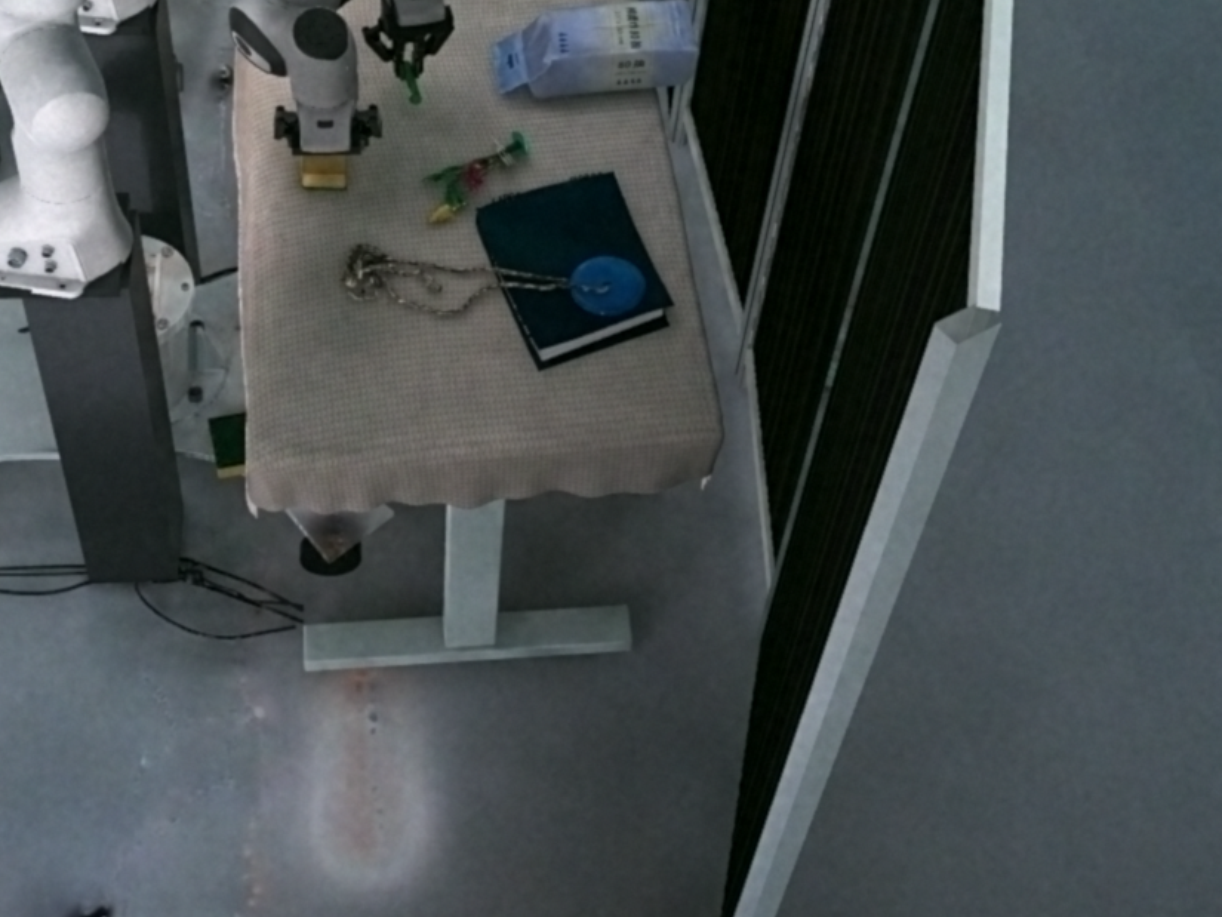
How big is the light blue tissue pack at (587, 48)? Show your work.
Physical span ≈ 29.9 cm
Endpoints: (495, 57), (696, 39)
Span in pixels = √((696 − 495)² + (57 − 39)²) = 202 px
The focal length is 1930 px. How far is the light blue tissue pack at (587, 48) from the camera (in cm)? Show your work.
Distance from the camera = focal length × physical span ÷ span in pixels = 1930 × 29.9 ÷ 202 = 285.7 cm
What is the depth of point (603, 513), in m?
3.265
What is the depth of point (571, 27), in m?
2.826
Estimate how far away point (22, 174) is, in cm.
242.0
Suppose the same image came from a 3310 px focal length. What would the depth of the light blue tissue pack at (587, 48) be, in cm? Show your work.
Distance from the camera = focal length × physical span ÷ span in pixels = 3310 × 29.9 ÷ 202 = 489.9 cm
